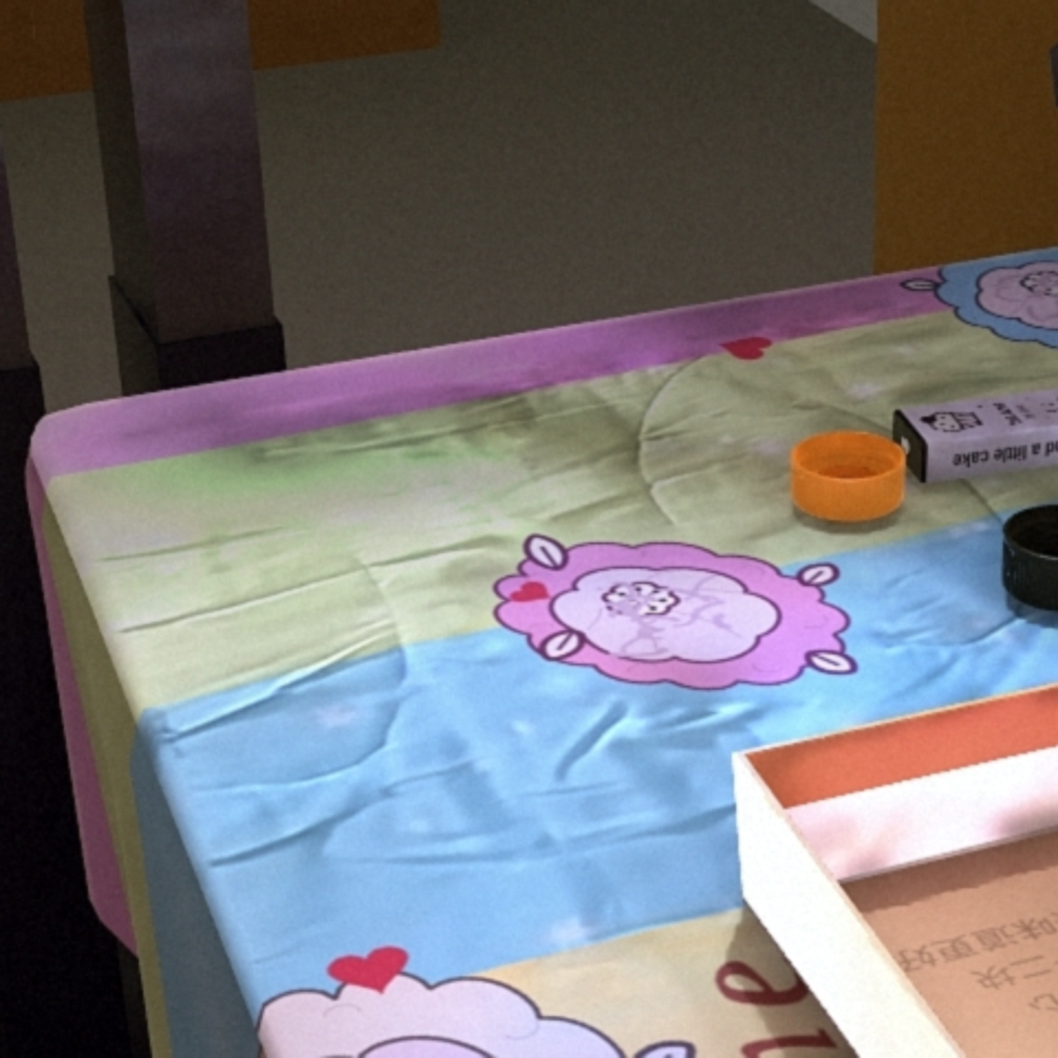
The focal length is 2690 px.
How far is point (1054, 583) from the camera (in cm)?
66.0
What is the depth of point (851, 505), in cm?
70.6
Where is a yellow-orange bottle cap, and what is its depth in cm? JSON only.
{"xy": [856, 463], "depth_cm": 73.2}
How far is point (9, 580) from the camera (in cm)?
104.0
